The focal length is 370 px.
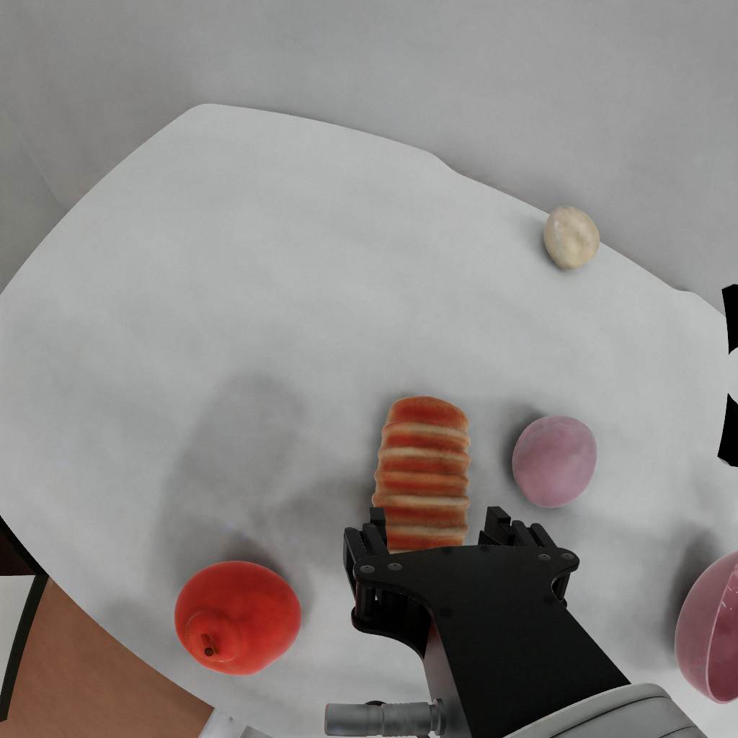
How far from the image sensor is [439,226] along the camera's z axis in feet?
1.175

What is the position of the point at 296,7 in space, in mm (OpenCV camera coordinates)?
(-85, -423, 285)

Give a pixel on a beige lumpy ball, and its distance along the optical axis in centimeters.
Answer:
(570, 226), 30.8 centimeters

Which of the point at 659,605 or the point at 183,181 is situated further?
the point at 183,181

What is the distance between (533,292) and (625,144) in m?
0.205

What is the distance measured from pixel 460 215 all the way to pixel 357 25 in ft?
0.843

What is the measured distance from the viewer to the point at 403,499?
0.705 ft

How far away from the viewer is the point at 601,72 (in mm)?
229

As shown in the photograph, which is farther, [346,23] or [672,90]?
[346,23]

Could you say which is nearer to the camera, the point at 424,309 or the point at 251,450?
the point at 251,450

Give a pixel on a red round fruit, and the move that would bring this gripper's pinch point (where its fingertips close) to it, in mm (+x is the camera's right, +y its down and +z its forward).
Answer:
[254,625], offset (-96, 48, -33)

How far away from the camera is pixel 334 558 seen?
23.2cm

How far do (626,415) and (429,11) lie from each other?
1.452ft

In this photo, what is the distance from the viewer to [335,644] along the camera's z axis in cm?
20.7

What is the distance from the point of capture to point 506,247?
35.4 cm

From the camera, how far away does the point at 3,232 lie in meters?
0.864

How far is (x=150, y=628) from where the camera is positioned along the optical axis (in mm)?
196

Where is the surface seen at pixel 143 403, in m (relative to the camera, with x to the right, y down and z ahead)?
(-0.184, 0.028, 0.266)

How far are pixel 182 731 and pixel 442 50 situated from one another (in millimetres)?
1542
